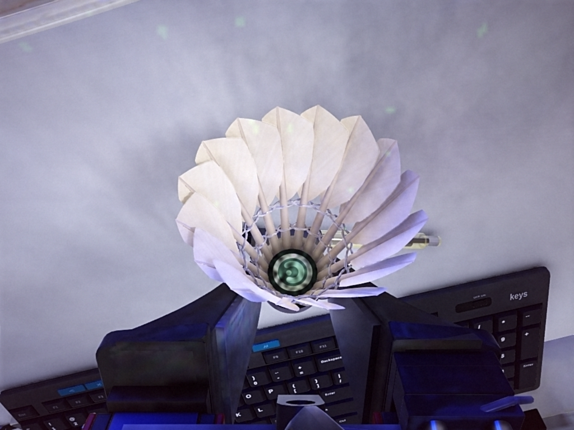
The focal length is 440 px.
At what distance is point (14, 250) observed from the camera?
229 mm

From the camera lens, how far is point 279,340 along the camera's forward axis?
33.4 cm

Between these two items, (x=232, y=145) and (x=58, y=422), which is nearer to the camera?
(x=232, y=145)

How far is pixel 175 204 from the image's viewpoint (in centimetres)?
22.1

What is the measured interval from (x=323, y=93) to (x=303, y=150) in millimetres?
57

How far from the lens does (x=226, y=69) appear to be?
0.556ft

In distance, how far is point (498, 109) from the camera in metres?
0.206

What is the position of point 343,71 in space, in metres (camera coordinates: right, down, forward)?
(0.023, -0.058, 0.178)

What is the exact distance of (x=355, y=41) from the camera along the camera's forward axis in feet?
0.554

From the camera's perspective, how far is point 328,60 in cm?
17.3

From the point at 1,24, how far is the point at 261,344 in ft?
0.843

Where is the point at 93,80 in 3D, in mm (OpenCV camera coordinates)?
(-73, -50, 165)

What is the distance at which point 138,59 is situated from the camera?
0.529 feet

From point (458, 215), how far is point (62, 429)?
0.349 meters

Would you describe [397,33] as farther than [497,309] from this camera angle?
No

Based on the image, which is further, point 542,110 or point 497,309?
point 497,309

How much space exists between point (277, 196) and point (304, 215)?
0.013 m
